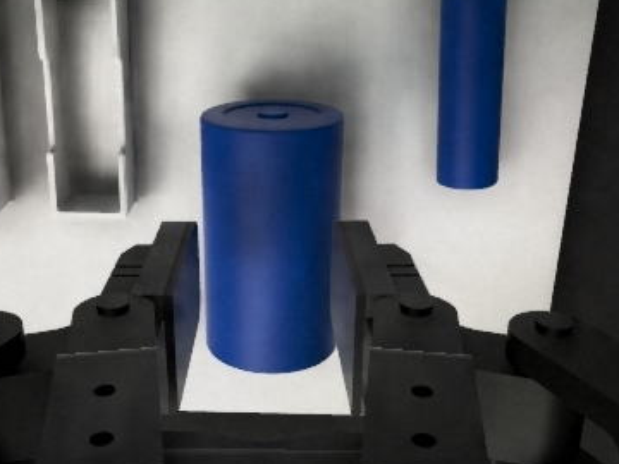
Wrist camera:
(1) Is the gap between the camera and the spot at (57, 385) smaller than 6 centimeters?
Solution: no
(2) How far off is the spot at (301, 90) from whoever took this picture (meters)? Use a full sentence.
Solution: The distance from the camera to the spot at (301, 90) is 0.194 meters.
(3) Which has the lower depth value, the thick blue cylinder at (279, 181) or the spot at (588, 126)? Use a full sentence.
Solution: Of the thick blue cylinder at (279, 181) and the spot at (588, 126), the lower depth value goes to the thick blue cylinder at (279, 181).
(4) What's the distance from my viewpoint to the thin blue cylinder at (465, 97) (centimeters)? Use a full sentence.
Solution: Looking through the camera, the thin blue cylinder at (465, 97) is about 18.2 centimeters away.
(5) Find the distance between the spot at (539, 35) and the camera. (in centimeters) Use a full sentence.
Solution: From the viewpoint of this photo, the spot at (539, 35) is 19.2 centimeters away.
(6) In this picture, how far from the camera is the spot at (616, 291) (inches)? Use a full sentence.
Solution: The camera sees the spot at (616, 291) at a depth of 8.8 inches.
